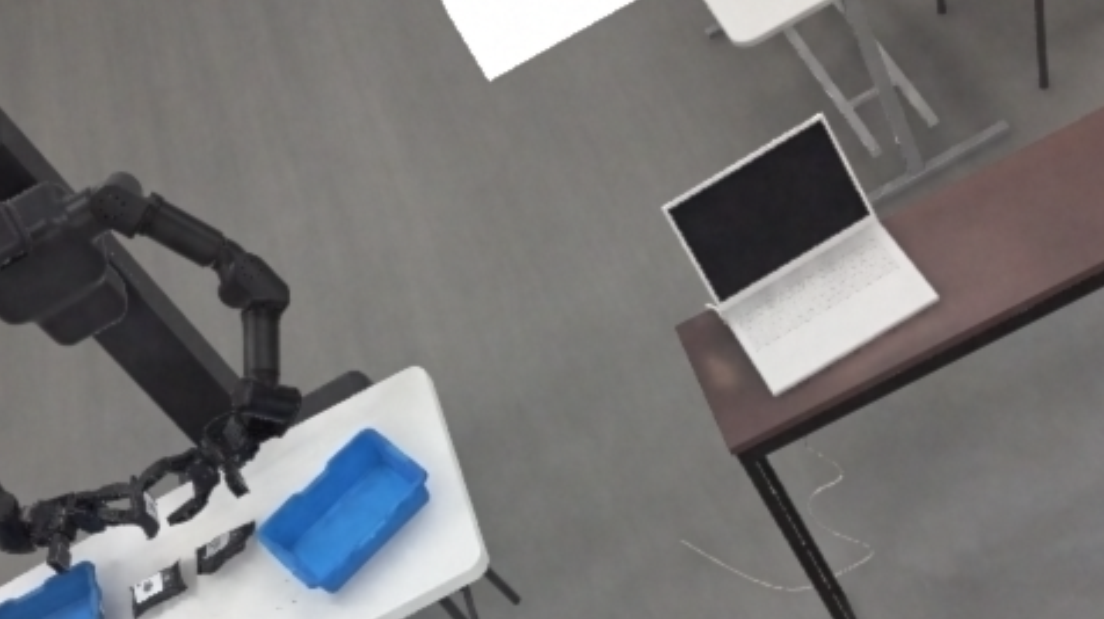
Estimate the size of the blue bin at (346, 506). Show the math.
Actual size ≈ 32.1 cm
Edge pixels: (287, 569), (406, 454)
Apparent size = √((406 - 287)² + (569 - 454)²) = 165 px
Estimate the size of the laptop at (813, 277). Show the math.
Actual size ≈ 38.9 cm
Edge pixels: (743, 160), (855, 347)
Apparent size = √((855 - 743)² + (347 - 160)²) = 218 px
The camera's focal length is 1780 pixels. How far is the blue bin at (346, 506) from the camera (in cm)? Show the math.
Depth = focal length · actual size / apparent size = 1780 · 32.1 / 165 = 346.3 cm
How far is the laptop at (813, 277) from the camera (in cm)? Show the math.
Depth = focal length · actual size / apparent size = 1780 · 38.9 / 218 = 317.6 cm
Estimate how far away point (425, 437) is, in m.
3.657
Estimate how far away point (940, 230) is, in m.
3.163
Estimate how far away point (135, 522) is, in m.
3.520
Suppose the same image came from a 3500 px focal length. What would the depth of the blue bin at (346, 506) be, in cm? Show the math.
Depth = focal length · actual size / apparent size = 3500 · 32.1 / 165 = 680.9 cm
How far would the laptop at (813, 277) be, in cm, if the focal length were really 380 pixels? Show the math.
Depth = focal length · actual size / apparent size = 380 · 38.9 / 218 = 67.8 cm
